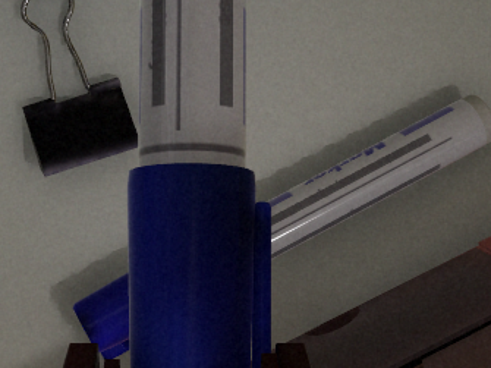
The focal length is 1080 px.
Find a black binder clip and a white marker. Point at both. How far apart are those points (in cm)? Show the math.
Black binder clip: pixel (50, 123), depth ≈ 27.4 cm
White marker: pixel (320, 205), depth ≈ 28.8 cm
Gap in the image plane ≈ 7.3 cm
Depth gap = 28.8 − 27.4 = 1.4 cm
Straight-line distance = √(gap in the image plane² + depth gap²) = √(7.3² + 1.4²) = 7.4 cm
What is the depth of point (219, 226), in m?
0.139
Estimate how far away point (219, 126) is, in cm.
14.1
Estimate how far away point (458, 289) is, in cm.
30.2
